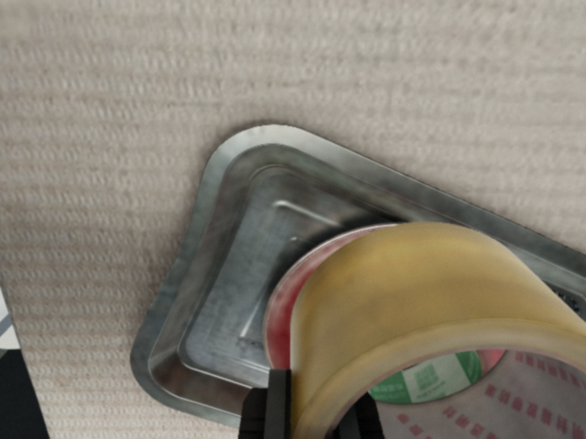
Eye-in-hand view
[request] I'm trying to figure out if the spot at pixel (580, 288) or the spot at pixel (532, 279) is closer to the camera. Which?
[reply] spot at pixel (532, 279)
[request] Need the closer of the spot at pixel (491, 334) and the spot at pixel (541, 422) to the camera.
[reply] spot at pixel (491, 334)
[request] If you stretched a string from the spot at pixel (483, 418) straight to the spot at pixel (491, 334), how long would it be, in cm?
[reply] 8.4
